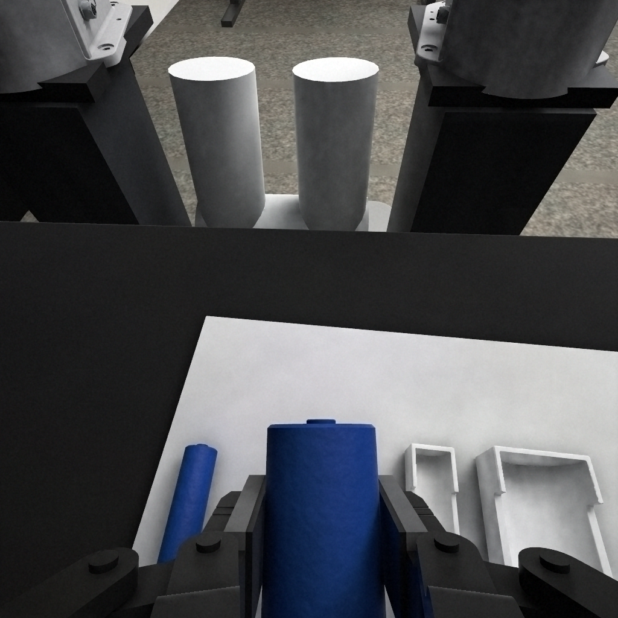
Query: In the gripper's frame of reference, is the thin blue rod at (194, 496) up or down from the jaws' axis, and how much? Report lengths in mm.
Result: down: 10mm
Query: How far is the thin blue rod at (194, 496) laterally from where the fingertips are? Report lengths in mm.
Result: left: 50mm
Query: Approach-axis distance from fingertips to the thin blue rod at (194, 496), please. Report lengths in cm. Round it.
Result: approx. 4cm
